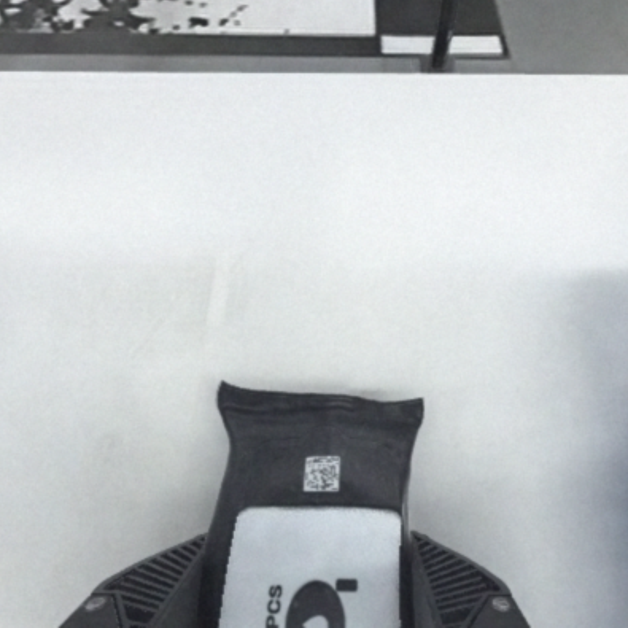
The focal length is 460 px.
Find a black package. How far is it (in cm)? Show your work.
Location: (352, 554)
Opposite edges: (214, 504), (409, 513)
Size in the image = sqrt((409 - 214)**2 + (513 - 504)**2) = 195 px
Actual size ~ 6.8 cm
Depth = focal length * actual size / size in the image = 460 * 6.8 / 195 = 16.0 cm
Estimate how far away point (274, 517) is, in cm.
15.2
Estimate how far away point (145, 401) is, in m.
0.223
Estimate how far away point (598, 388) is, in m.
0.227
